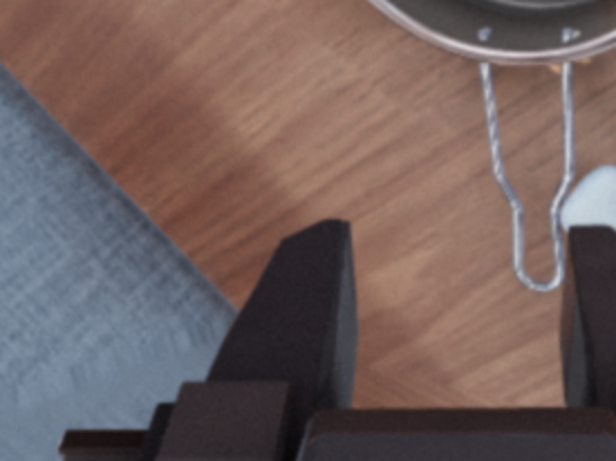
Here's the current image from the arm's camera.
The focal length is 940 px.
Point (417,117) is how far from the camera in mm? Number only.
270
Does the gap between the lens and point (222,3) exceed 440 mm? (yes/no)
No
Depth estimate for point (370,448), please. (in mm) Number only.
78
